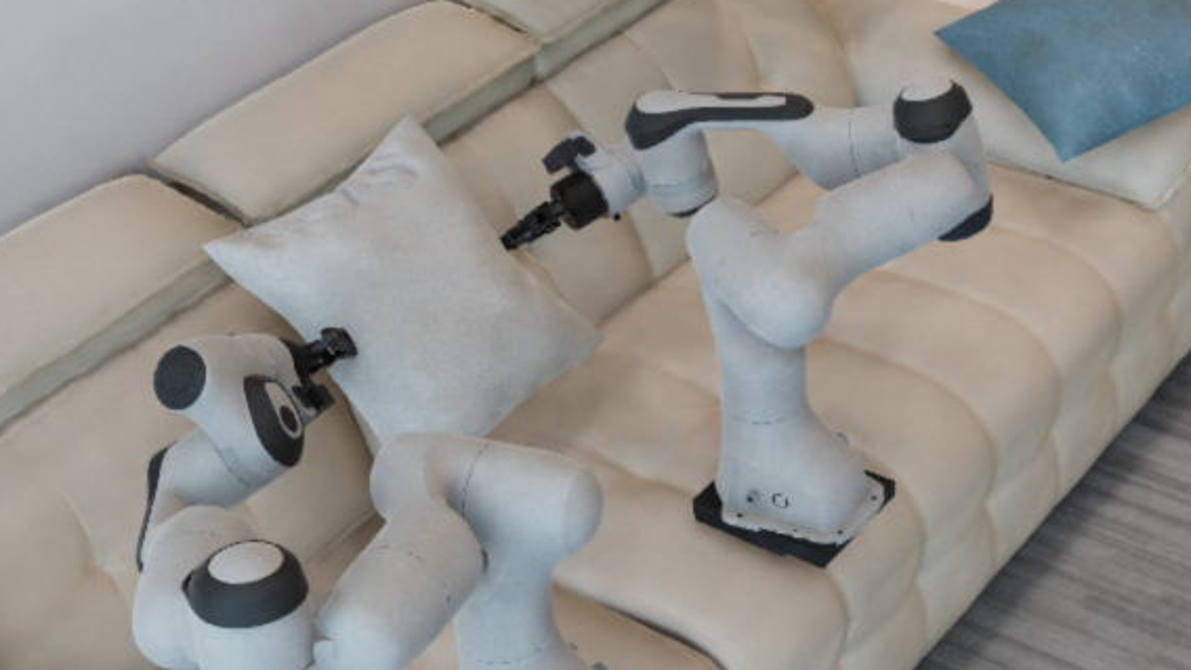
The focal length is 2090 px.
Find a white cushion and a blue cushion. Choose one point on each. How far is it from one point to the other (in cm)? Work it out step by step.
White cushion: pixel (437, 280), depth ≈ 266.5 cm
Blue cushion: pixel (1103, 30), depth ≈ 334.6 cm
Offset in the image plane ≈ 102.1 cm
Depth offset = 334.6 - 266.5 = 68.1 cm
Distance = sqrt(offset in the image plane^2 + depth offset^2) = sqrt(102.1^2 + 68.1^2) = 122.7 cm
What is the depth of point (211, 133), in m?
2.850
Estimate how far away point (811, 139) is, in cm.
279.7
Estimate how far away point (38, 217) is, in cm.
268.6
